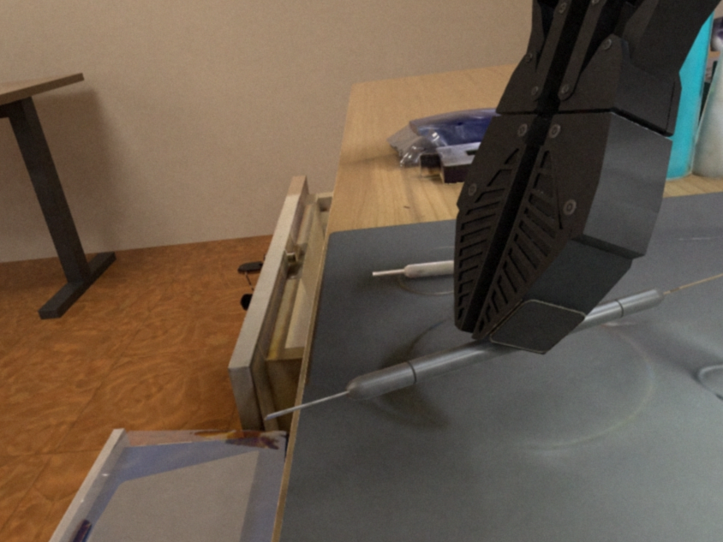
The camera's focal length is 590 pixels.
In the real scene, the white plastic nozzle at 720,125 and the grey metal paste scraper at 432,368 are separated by 38 cm, point to point.
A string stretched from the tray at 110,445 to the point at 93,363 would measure 148 cm.
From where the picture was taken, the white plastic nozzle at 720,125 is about 44 cm away.
